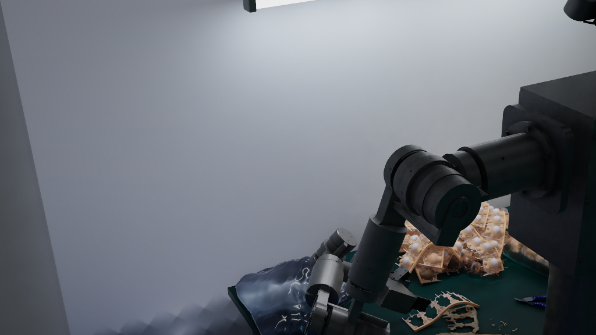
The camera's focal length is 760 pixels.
**Question:** Calculate the distance from the spot at pixel x=444, y=228 to the blue handled cutting pliers at x=529, y=299.
**Answer:** Best guess: 2.6 feet.

**Question:** please estimate depth for the blue handled cutting pliers at x=529, y=299
**Answer:** It's 6.0 feet away.

**Question:** If I'm looking through this camera, how far away is the spot at pixel x=277, y=312?
**Answer:** 5.8 feet, roughly.

**Question:** Looking at this photo, what's the depth of the spot at pixel x=585, y=107?
**Answer:** About 4.0 feet.

**Question:** The spot at pixel x=592, y=177 is how far from the spot at pixel x=238, y=296?
**Answer:** 3.1 feet or so.

**Question:** Estimate the distance from the camera to the spot at pixel x=470, y=173.
**Answer:** Approximately 3.9 feet.

**Question:** Find the depth of the spot at pixel x=444, y=228.
**Answer:** Its depth is about 3.7 feet.

**Question:** Give an estimate of the distance between the spot at pixel x=585, y=107 and the spot at pixel x=479, y=220.
**Answer:** Estimated: 2.7 feet.

